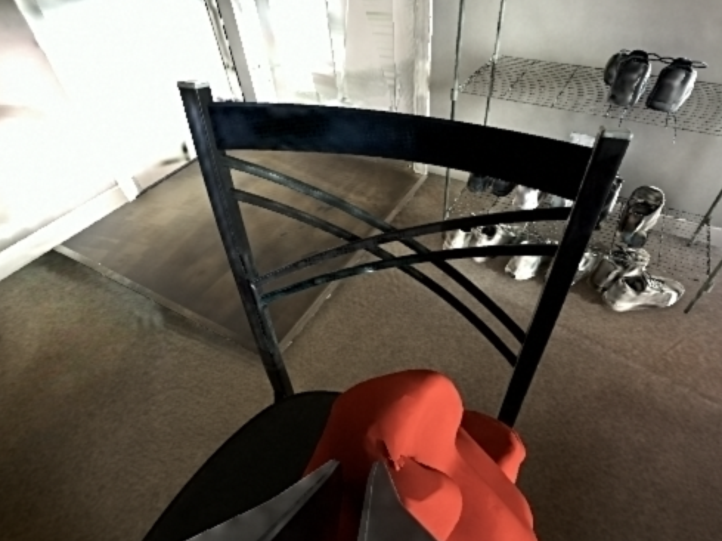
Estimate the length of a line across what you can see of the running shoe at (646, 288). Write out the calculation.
Real size: about 27.2 cm
Edges: (605, 292), (681, 285)
Size in the image = sqrt((681 - 605)^2 + (292 - 285)^2) = 76 px
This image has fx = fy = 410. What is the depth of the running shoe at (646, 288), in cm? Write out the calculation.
Depth = focal length * real size / size in the image = 410 * 27.2 / 76 = 146.7 cm
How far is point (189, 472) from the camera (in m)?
1.043
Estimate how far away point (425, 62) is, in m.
1.702
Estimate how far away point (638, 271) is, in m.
1.497
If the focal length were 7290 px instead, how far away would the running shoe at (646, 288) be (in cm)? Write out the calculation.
Depth = focal length * real size / size in the image = 7290 * 27.2 / 76 = 2609.1 cm
